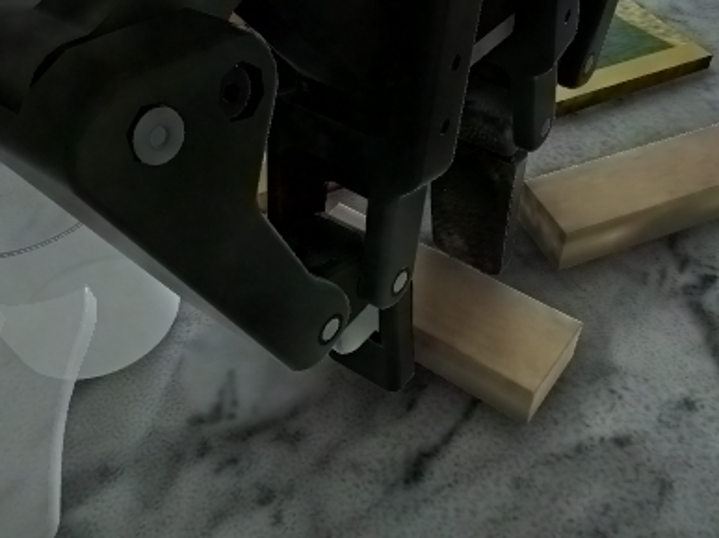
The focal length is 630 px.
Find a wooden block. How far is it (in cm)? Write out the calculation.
Location: (461, 331)
Endpoints: (454, 383), (503, 283)
Apparent size = √((503 − 454)² + (383 − 283)²) = 111 px
True size ≈ 2.8 cm
Distance from the camera = focal length × true size / apparent size = 630 × 2.8 / 111 = 15.9 cm
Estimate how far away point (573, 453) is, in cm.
14.5
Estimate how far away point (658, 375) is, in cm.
15.7
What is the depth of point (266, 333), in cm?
8.4
